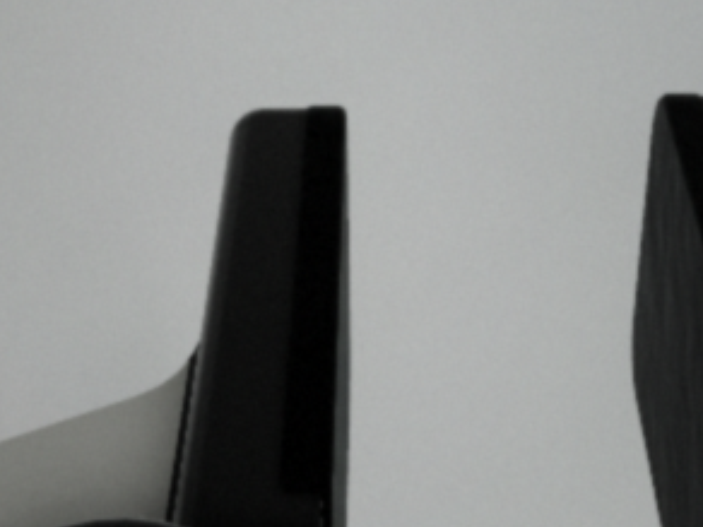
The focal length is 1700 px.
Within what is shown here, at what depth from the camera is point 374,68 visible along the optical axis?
202 millimetres

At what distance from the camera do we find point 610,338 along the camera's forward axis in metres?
0.23

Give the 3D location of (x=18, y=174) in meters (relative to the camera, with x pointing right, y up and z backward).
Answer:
(-0.039, 0.010, -0.198)

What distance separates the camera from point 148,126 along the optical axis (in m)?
0.20

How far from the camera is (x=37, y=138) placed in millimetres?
196

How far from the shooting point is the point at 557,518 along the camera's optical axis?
0.25 metres

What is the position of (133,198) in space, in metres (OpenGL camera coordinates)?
(-0.026, 0.008, -0.204)

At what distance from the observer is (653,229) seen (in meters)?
0.10

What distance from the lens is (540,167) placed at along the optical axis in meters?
0.22

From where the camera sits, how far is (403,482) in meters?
0.24

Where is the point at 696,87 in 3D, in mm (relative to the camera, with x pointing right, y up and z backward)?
(44, 23, -216)

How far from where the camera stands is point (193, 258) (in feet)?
0.69

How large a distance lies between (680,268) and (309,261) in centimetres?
2.1
